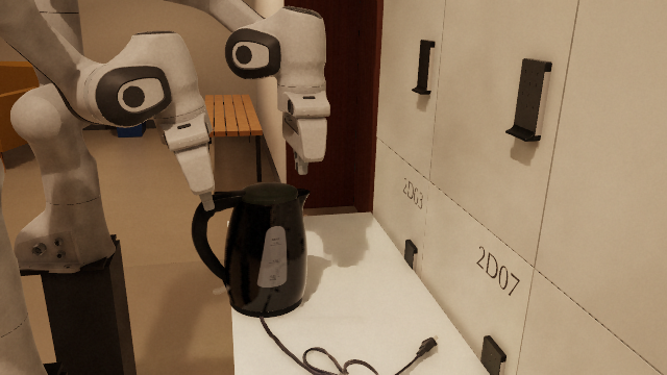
<question>The black power cord near x=281, y=346 — depth?</question>
<answer>884 mm.</answer>
<question>I'm trying to figure out if the black electric kettle near x=263, y=249 or the locker door near x=508, y=166 is closer to the camera. Which?</question>
<answer>The locker door.</answer>
<question>Find which of the surface at x=252, y=65 and the surface at x=34, y=31 lies farther from the camera.</question>
<answer>The surface at x=252, y=65.</answer>
<question>Is the surface at x=511, y=50 located more distant from the camera compared to the surface at x=606, y=209? Write 1 for yes and 0 for no.</question>
<answer>1</answer>
<question>distance camera the surface at x=529, y=107</question>
<answer>698 mm.</answer>
<question>How far into the scene is the surface at x=102, y=101, counting from the camera?</question>
<answer>762 mm.</answer>
<question>The surface at x=94, y=367: less than 3000 mm from camera? Write 1 for yes and 0 for no.</question>
<answer>1</answer>
